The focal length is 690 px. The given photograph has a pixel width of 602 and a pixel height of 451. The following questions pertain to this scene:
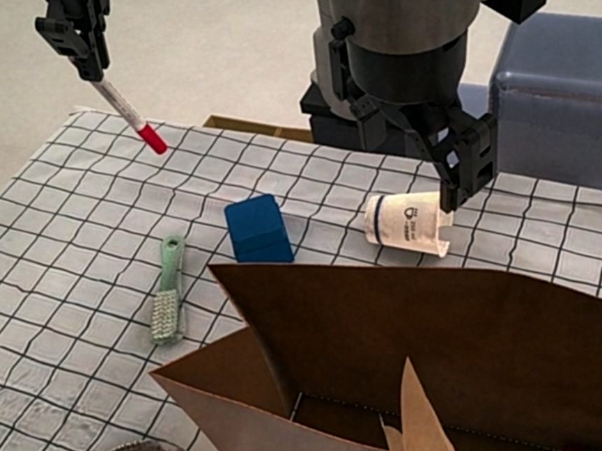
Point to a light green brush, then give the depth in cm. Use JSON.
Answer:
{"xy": [167, 305], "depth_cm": 77.7}

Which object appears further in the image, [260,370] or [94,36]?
[94,36]

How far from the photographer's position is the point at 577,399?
1.578ft

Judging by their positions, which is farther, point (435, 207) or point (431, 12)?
point (435, 207)

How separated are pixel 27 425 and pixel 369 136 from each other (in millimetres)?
470

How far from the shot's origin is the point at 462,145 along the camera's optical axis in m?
0.43

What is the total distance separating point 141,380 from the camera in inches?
28.90

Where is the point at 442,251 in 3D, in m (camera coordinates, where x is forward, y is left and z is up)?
(0.766, -0.160, -0.029)

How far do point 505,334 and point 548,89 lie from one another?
1.784ft

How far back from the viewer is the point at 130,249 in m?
0.86

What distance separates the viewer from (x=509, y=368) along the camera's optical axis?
49.0 centimetres

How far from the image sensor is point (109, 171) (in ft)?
3.13

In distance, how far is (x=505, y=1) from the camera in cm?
42.0

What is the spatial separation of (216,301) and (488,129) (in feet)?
1.44

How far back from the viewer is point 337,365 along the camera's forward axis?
1.908 ft

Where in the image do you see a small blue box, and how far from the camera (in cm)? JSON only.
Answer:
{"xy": [264, 245], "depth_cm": 77.4}

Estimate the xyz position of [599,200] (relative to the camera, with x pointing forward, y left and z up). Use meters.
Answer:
(0.764, -0.339, 0.029)

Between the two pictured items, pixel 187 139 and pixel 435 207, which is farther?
pixel 187 139

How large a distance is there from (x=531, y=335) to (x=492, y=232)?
12.92 inches

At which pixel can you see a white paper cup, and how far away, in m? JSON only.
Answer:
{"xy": [383, 212], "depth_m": 0.753}
